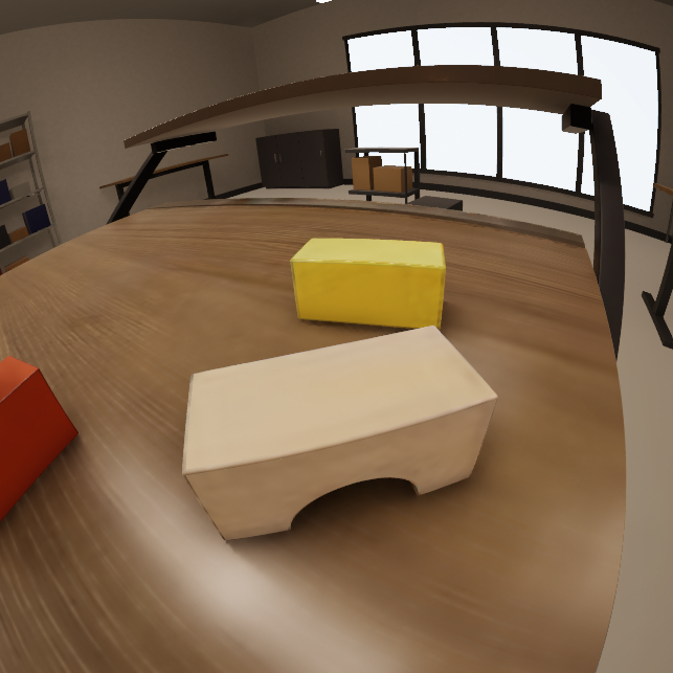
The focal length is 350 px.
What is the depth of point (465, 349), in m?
0.121
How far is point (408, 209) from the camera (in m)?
0.307
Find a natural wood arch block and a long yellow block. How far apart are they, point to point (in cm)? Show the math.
Natural wood arch block: pixel (245, 455), depth ≈ 5.7 cm
Long yellow block: pixel (359, 290), depth ≈ 13.3 cm
Offset in the image plane ≈ 5.1 cm
Depth offset = 13.3 − 5.7 = 7.6 cm
Distance = √(offset in the image plane² + depth offset²) = √(5.1² + 7.6²) = 9.2 cm
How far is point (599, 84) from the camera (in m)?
0.126
